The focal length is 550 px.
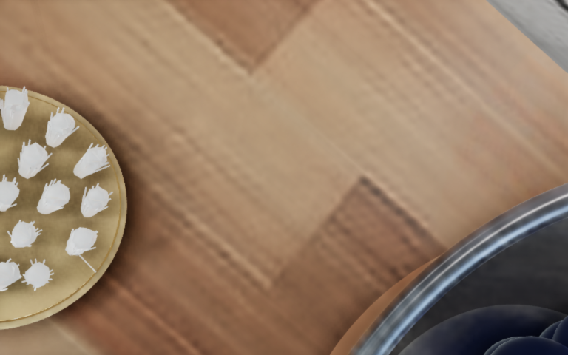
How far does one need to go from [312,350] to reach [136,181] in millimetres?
48

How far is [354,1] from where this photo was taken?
11.7 cm

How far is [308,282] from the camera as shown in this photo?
0.109 meters

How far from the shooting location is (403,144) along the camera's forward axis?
0.115 meters

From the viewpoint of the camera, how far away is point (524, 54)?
0.396ft

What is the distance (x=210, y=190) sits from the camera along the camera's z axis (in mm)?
109

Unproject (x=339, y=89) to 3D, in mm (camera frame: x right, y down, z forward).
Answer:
(12, -18, 114)

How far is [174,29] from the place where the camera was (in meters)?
0.111

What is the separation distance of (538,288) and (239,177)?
0.065 m

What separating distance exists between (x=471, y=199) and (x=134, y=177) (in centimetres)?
6.9

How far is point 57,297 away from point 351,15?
0.079 metres

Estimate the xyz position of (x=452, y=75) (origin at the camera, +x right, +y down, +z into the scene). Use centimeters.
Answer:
(3.6, -2.2, 11.8)

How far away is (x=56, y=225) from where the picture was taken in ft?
0.303

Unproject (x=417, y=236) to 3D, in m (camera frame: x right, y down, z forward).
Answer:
(0.027, 0.012, 0.113)

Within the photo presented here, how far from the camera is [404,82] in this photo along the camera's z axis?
11.6cm

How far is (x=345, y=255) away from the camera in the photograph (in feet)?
0.363

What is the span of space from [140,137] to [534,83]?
8.5 cm
